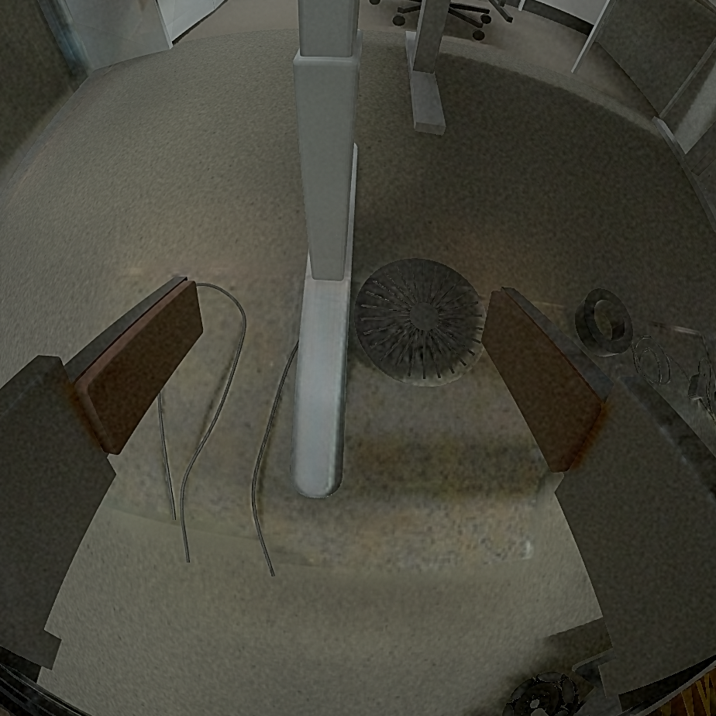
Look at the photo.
Work out how much farther the spot at pixel (445, 283) lies from the camera than the spot at pixel (641, 409) does.
Answer: About 52.5cm further away.
What's the camera-distance offset of the spot at pixel (270, 266) beyond the spot at pixel (261, 449)?
Answer: Roughly 8.9cm.
Is the spot at pixel (423, 156) nearer to the camera than the round floor air vent near (428, 326), or the other way round?
Answer: The round floor air vent near (428, 326), it seems.
Estimate the distance from the camera to the spot at pixel (334, 390).
Answer: 48.5cm or so.
the depth at the spot at pixel (244, 401)?
Answer: Depth: 50.6cm.
